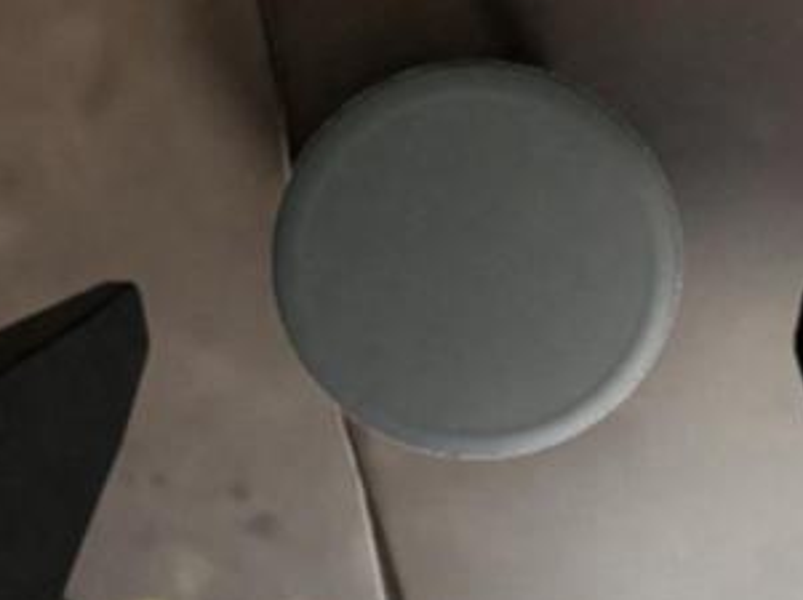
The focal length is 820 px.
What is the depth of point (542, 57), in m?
0.16
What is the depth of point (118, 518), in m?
0.19
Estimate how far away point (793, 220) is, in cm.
16.9
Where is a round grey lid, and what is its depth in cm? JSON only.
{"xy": [446, 196], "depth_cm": 12.2}
